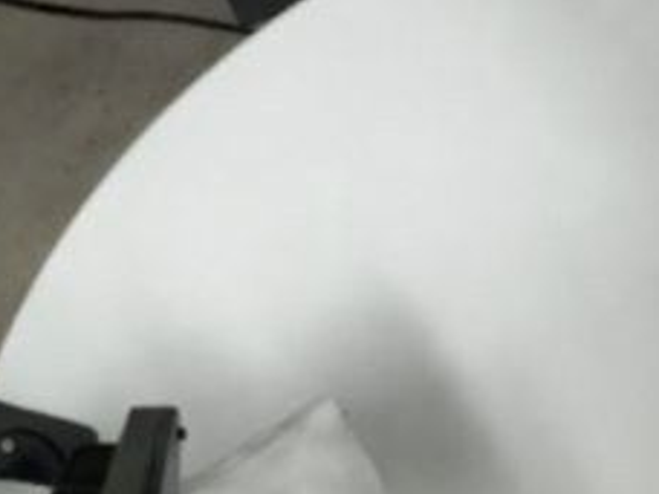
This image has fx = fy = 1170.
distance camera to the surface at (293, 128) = 619 mm
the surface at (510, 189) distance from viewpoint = 608 mm
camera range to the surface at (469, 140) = 608 mm
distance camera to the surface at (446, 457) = 626 mm
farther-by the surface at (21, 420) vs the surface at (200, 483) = 166 mm
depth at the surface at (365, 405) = 628 mm
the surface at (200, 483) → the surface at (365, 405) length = 164 mm
